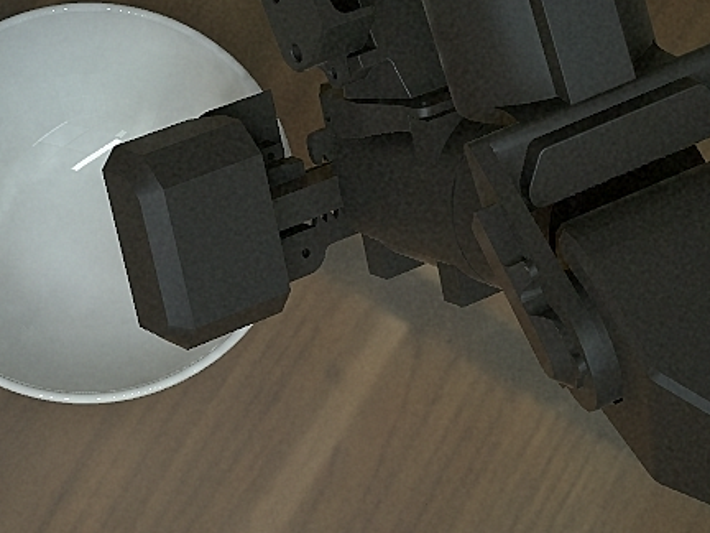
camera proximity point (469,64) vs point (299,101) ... Point (469,64)
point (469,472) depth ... 843 millimeters
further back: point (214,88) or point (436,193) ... Point (214,88)
